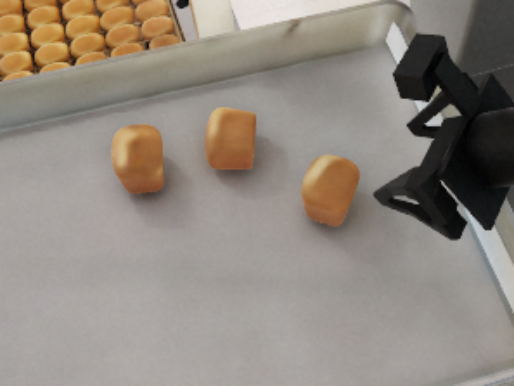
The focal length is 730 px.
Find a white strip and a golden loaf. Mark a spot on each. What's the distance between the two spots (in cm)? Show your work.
White strip: pixel (492, 248), depth ~ 65.7 cm
Golden loaf: pixel (333, 179), depth ~ 65.1 cm
Difference in the image plane ~ 15.7 cm
Depth difference = 65.7 - 65.1 = 0.6 cm
Distance = sqrt(difference in the image plane**2 + depth difference**2) = sqrt(15.7**2 + 0.6**2) = 15.7 cm
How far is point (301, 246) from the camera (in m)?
0.67
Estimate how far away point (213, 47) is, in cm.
75.4
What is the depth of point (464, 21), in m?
1.04
